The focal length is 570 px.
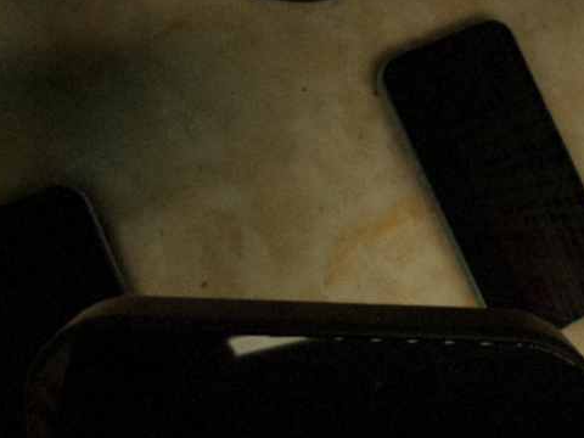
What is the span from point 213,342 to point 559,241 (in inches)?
9.04

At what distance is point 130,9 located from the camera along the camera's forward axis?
0.861 feet

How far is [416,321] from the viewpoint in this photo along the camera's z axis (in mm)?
69

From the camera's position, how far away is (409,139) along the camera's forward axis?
254 millimetres

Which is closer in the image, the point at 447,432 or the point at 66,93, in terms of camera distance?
the point at 447,432

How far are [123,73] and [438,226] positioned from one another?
0.527 ft

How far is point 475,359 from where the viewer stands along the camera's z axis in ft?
0.220

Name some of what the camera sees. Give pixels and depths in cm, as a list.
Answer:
- black phone [529, 219]: 25.6 cm

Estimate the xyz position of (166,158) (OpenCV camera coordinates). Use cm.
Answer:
(-5.6, -2.7, 25.8)

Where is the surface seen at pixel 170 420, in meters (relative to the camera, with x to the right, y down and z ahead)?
(-0.015, 0.024, 0.072)

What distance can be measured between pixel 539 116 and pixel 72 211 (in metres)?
0.213

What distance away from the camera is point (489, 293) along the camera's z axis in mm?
252

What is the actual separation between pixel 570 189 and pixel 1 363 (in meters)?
0.255

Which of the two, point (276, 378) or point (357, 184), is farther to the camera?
point (357, 184)

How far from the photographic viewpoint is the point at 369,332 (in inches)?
2.66

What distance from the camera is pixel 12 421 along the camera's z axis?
0.235 meters

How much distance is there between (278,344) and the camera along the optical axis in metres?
0.069
